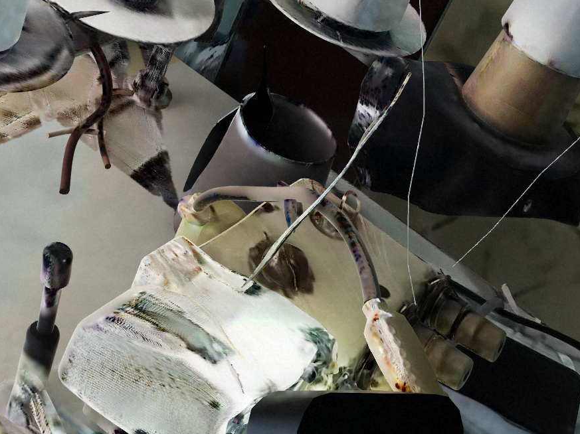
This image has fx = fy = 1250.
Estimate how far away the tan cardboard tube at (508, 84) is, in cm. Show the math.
Real size ≈ 6.6 cm
Opposite edges: (477, 65), (565, 119)
Size in pixels = √((565 − 477)² + (119 − 65)²) = 103 px
Depth = focal length × real size / size in pixels = 1250 × 6.6 / 103 = 80.1 cm
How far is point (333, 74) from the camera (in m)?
1.216
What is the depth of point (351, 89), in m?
1.230
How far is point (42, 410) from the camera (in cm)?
53.1
